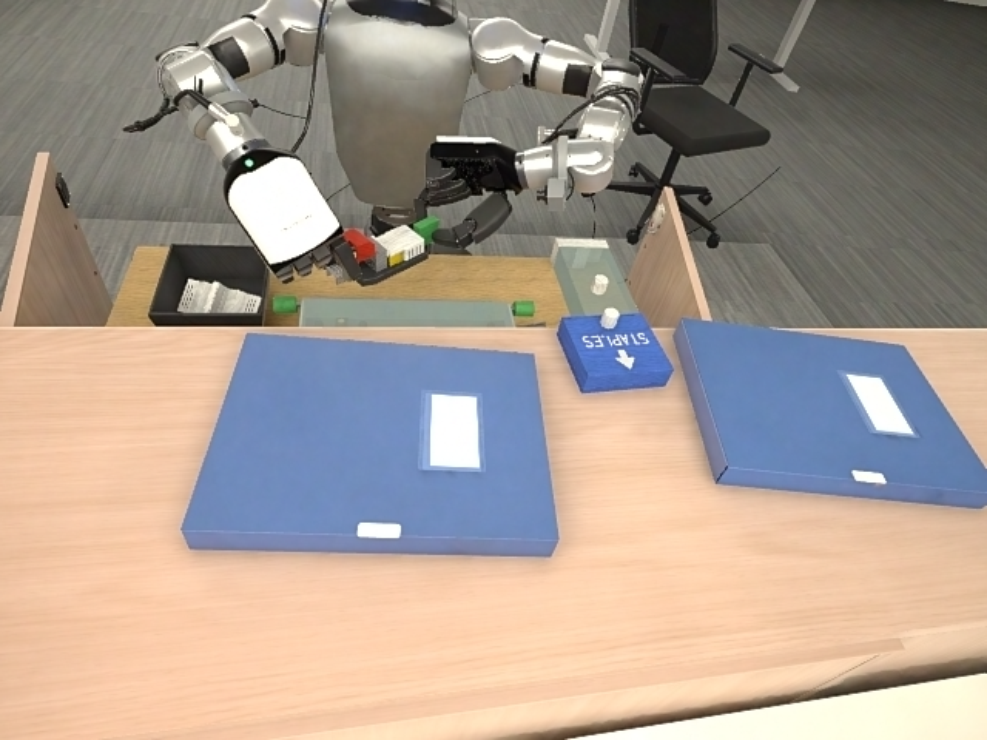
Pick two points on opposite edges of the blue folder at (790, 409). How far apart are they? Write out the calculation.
Real size ≈ 32.5 cm
Edges: (690, 400), (957, 425)
Size in the image = √((957 - 690)² + (425 - 400)²) = 268 px
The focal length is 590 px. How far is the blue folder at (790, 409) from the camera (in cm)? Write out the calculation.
Distance from the camera = focal length · real size / size in the image = 590 · 32.5 / 268 = 71.5 cm
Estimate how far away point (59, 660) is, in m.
0.435
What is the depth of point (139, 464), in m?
0.551
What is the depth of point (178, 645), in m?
0.454
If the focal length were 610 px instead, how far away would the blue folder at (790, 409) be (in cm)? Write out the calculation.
Distance from the camera = focal length · real size / size in the image = 610 · 32.5 / 268 = 74.0 cm
